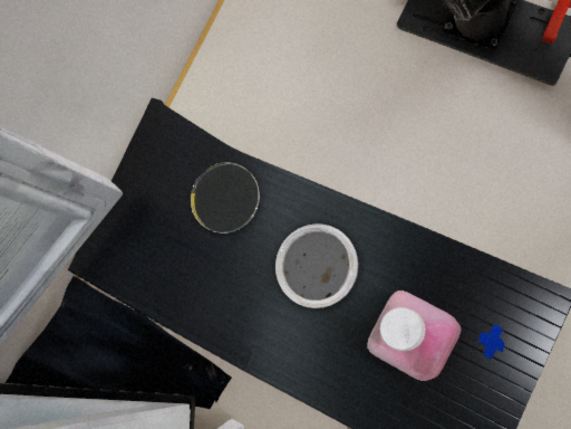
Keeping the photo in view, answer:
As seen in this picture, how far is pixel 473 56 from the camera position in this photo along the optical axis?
108.2cm

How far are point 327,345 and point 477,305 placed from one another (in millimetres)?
183

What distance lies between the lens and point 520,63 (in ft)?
3.456

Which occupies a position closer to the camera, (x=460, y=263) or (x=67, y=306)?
(x=460, y=263)

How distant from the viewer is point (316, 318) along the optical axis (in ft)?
2.982

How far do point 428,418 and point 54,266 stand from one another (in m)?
0.487

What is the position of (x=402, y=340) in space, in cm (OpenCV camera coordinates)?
(10.7, 11.5, 68.6)

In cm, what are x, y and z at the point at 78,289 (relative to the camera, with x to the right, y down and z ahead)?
(-27.5, 10.0, 99.7)

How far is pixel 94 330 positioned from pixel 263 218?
0.268 meters

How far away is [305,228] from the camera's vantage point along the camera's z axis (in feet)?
3.038

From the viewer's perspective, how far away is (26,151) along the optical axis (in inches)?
29.86

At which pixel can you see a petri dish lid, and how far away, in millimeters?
(231, 191), 968 millimeters

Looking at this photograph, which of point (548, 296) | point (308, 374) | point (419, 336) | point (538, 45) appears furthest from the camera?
point (538, 45)

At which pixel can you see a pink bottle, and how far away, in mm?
(407, 346), 684 mm

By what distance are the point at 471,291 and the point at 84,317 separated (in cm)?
49.6

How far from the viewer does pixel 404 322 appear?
2.260 feet

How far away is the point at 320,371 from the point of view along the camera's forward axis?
2.939ft

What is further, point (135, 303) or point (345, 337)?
point (135, 303)

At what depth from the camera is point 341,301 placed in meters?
0.905
